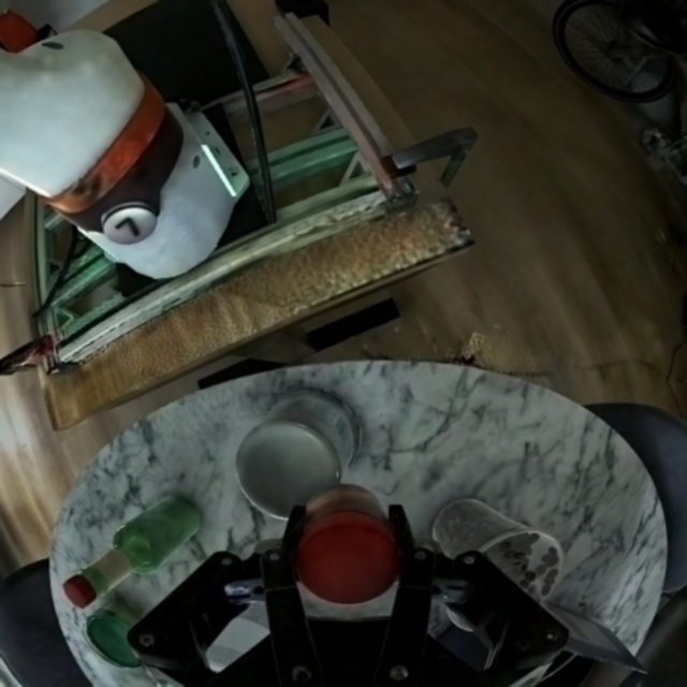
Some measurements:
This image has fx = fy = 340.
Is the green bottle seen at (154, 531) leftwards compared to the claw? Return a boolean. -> true
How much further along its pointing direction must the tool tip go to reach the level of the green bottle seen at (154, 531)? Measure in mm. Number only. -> 54
